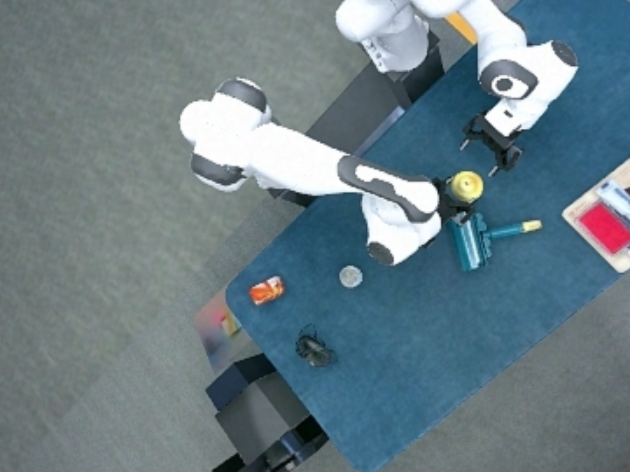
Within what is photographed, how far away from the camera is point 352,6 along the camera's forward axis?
1354 mm

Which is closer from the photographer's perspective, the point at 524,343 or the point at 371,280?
the point at 524,343

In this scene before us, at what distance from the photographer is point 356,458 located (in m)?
1.666

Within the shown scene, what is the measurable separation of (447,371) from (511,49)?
87.1 centimetres

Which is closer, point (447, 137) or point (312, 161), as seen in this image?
point (312, 161)

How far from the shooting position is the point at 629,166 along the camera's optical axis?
151.2 cm

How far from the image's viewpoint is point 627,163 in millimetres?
1514

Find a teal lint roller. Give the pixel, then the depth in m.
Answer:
(464,236), 1.570 m

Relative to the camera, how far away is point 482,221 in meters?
1.583

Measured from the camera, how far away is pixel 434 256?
5.386ft

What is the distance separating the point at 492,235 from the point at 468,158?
231 millimetres

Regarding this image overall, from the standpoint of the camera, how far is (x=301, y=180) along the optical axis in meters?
1.119

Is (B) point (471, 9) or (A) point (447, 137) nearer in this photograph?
(B) point (471, 9)

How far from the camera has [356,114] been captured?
8.152 feet

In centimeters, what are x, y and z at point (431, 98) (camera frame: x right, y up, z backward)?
(33.4, 39.5, -167.5)

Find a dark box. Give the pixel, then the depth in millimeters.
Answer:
(280, 462), 2185 millimeters

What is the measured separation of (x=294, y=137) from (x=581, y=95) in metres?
0.894

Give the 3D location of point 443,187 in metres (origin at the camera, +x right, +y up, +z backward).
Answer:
(0.316, 0.118, -1.433)

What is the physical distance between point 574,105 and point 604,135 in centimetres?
10.9
